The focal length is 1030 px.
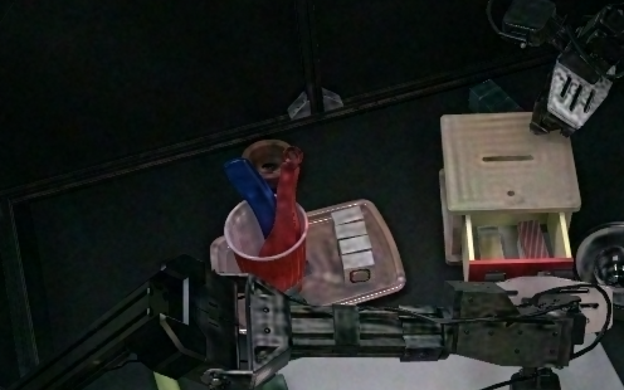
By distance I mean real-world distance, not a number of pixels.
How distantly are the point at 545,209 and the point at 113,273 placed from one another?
53.1cm

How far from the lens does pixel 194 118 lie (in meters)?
1.379

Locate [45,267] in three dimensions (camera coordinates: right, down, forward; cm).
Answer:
(-33.5, 9.1, 130.3)

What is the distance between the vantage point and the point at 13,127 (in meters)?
1.301

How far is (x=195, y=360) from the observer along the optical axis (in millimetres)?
807

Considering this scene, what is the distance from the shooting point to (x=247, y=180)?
1172mm

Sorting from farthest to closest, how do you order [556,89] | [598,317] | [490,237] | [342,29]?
[342,29], [490,237], [556,89], [598,317]

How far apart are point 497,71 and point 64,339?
0.691 meters

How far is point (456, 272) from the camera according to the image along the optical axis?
1.250 metres

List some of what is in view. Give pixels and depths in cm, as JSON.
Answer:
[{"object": "blue utensil", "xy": [263, 201], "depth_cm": 118.2}, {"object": "red utensil", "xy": [281, 242], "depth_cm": 119.2}]

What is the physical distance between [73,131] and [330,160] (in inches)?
13.20

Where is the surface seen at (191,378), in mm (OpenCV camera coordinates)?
(-97, 148, 835)

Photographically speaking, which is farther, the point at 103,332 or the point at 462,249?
the point at 462,249

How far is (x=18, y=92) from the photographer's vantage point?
49.69 inches

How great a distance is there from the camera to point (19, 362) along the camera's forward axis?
119.3cm

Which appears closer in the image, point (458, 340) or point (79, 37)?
point (458, 340)

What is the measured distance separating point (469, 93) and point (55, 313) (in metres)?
0.611

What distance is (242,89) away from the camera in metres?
1.366
